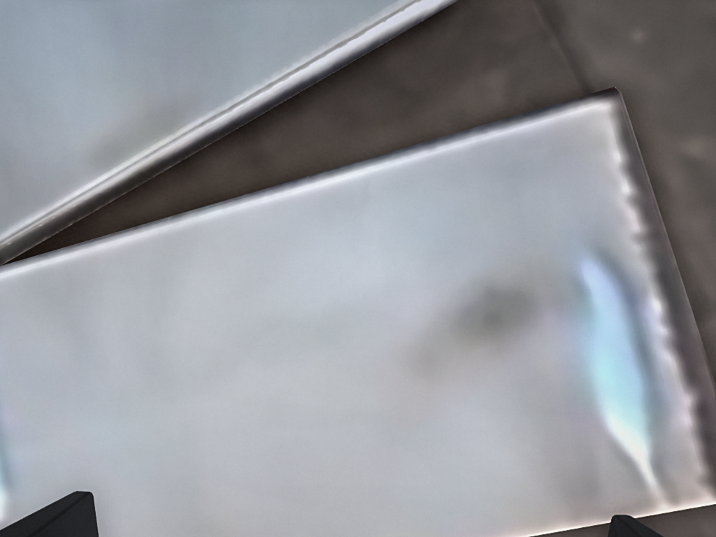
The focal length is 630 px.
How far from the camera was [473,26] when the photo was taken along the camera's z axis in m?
0.134

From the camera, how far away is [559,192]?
0.116 meters

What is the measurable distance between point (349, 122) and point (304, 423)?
0.213ft

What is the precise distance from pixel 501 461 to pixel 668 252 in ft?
0.160

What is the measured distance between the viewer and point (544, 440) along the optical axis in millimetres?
117

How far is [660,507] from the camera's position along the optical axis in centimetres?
11.4

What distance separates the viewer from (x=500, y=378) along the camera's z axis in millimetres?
118

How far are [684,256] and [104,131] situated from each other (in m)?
0.122

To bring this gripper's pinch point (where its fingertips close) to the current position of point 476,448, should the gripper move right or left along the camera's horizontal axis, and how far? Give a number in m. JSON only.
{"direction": "right", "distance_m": 0.024}

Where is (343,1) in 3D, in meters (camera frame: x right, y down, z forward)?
(-0.003, -0.052, 0.123)

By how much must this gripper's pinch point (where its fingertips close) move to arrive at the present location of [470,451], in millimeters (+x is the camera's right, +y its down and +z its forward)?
(23, -12, 8)

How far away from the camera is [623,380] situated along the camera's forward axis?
0.114 m

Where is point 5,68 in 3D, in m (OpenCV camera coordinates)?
(-0.076, -0.043, 0.136)

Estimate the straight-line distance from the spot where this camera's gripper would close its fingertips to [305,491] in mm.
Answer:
17

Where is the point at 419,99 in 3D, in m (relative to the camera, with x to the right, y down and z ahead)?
(0.013, -0.037, 0.136)

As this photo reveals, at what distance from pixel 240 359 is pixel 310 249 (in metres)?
0.026

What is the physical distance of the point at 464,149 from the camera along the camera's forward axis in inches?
4.68

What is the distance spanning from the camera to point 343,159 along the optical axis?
0.139m

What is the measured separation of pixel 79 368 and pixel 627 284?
0.364ft

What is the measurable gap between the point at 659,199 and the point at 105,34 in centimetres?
11.9

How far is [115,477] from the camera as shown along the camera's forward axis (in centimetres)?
13.2
